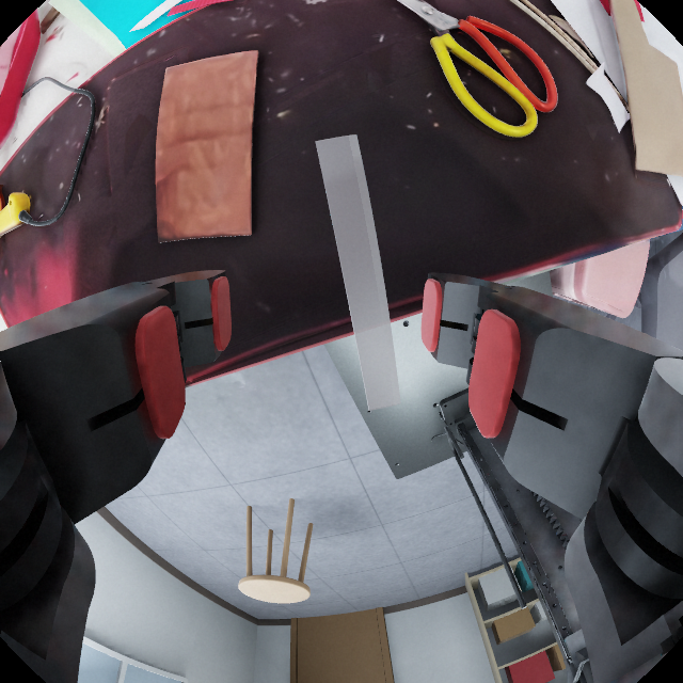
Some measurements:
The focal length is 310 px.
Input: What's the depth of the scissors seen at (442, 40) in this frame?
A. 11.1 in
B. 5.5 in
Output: B.
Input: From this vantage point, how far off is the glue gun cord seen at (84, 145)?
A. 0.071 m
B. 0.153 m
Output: B.
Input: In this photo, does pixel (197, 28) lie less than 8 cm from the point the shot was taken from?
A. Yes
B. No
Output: B.
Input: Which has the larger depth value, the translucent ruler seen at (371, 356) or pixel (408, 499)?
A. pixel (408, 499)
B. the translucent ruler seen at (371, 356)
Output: A.
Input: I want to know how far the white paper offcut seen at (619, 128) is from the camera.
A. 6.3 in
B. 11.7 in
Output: A.
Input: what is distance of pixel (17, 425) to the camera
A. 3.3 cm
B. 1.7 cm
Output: A.
